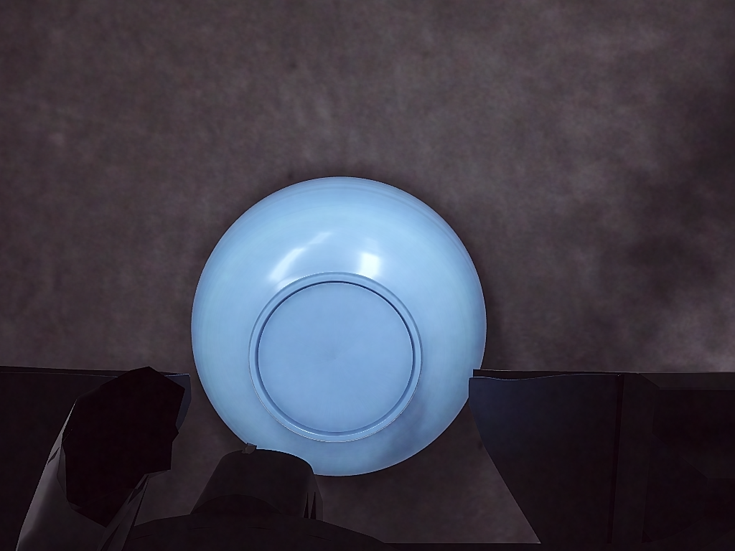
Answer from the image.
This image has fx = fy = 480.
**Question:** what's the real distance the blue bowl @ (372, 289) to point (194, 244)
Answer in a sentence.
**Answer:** The direct distance between the blue bowl @ (372, 289) and point (194, 244) works out to 0.101 meters.

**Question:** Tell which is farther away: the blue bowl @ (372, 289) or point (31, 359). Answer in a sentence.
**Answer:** Of the two, the blue bowl @ (372, 289) and point (31, 359), the farther is point (31, 359).

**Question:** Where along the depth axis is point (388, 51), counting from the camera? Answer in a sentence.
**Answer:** Measured from the camera, point (388, 51) is 0.213 meters away.

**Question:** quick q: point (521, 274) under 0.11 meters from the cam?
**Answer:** No

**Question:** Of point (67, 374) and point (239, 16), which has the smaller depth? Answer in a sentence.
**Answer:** Between point (67, 374) and point (239, 16), the one that comes first in depth is point (67, 374).

